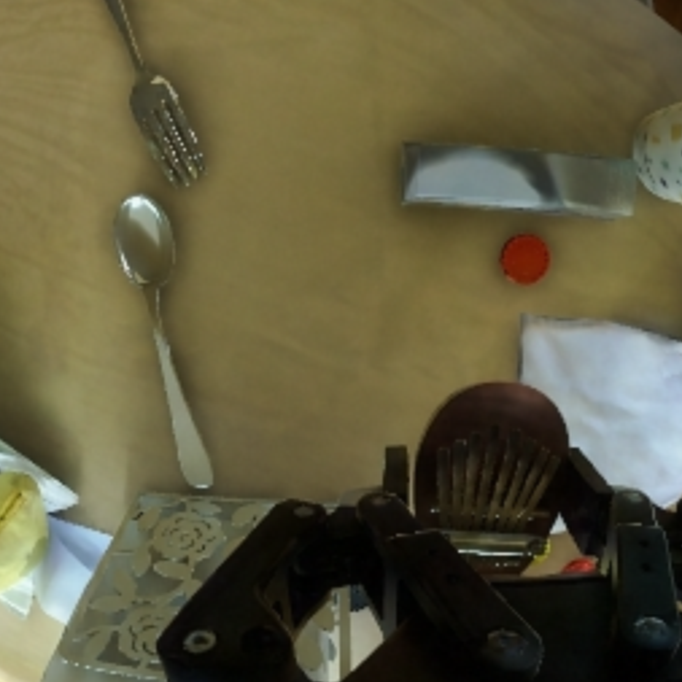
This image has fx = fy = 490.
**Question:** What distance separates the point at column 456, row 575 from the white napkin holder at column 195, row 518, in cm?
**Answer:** 27.0 centimetres

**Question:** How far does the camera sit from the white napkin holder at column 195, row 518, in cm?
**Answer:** 30.9 centimetres

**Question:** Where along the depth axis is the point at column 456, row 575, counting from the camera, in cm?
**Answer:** 8.0 centimetres

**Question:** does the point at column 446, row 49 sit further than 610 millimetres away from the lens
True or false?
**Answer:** false

